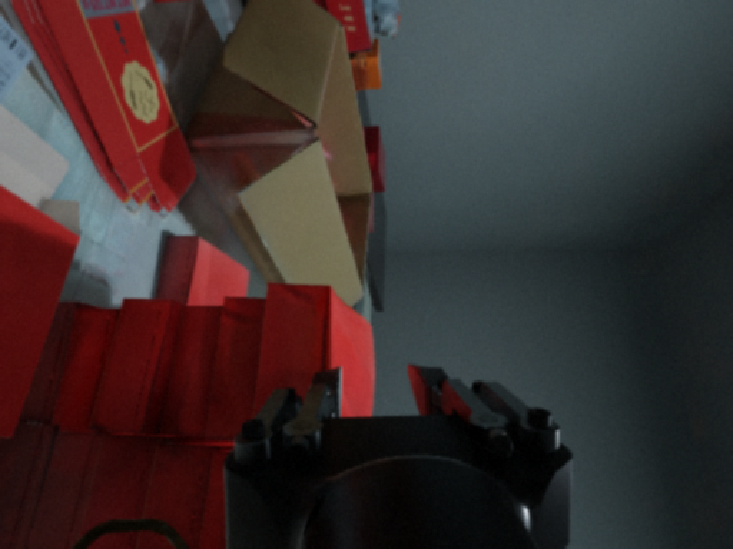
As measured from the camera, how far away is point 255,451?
4.23 inches

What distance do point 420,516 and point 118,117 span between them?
50.3cm

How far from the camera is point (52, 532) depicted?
0.291 metres

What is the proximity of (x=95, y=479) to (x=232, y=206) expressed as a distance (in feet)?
1.498

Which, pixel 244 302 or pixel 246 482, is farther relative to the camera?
pixel 244 302

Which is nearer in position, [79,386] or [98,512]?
[98,512]

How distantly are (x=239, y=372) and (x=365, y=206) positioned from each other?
2.451 ft

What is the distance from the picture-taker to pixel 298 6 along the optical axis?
61.9cm

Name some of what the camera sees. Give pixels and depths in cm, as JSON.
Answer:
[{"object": "flattened red cartons", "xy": [98, 52], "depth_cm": 41.4}, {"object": "red box", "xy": [139, 342], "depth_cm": 31.7}, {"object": "big cardboard box", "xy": [309, 160], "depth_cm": 55.2}]

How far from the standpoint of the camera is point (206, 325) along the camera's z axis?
0.330 m

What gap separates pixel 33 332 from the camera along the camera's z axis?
0.989 feet

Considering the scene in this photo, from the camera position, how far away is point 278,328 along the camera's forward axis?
0.266m

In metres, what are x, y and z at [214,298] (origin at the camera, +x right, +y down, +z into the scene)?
(-0.203, 0.032, 0.563)

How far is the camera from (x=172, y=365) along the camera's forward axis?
1.058 feet

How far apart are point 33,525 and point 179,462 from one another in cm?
11.0

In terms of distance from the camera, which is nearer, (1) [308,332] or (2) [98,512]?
(1) [308,332]

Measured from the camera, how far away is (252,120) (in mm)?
571

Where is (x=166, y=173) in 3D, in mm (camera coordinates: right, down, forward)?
(-248, -125, 524)
